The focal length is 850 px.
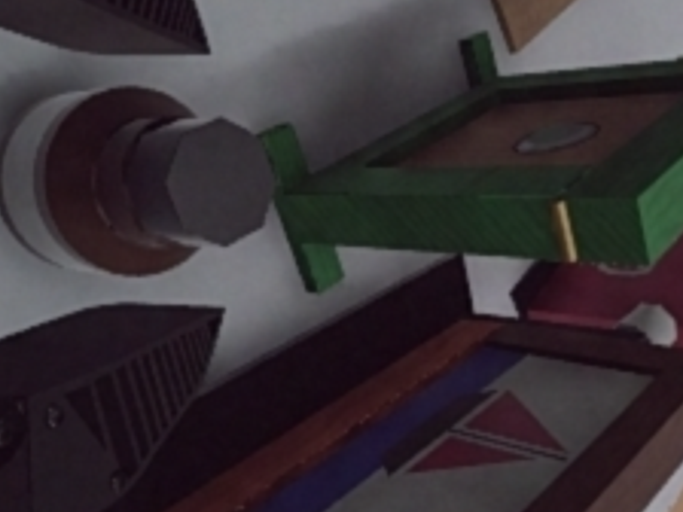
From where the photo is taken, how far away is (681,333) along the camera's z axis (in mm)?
357

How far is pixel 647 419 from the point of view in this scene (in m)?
0.254

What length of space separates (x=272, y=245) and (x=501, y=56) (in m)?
0.160

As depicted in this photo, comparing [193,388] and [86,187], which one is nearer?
[193,388]

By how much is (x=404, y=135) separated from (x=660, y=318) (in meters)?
0.126

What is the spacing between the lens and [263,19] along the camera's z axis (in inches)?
12.14

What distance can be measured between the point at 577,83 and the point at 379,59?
0.265 feet

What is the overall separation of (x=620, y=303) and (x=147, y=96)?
0.242 meters

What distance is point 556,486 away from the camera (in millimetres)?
233

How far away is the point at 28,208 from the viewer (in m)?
0.239

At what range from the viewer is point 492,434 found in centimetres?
27.5

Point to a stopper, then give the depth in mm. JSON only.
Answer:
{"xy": [190, 172], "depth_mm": 212}

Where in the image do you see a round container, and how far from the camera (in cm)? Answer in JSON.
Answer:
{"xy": [65, 166], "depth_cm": 22.9}

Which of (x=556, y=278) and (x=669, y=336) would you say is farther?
(x=556, y=278)

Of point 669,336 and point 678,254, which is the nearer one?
point 669,336

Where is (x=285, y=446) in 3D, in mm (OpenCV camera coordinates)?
(-17, 65, 298)

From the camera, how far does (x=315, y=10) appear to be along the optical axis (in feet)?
1.061

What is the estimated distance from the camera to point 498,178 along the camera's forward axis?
0.251 m

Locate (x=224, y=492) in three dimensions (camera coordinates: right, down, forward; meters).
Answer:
(-0.034, 0.074, 0.279)
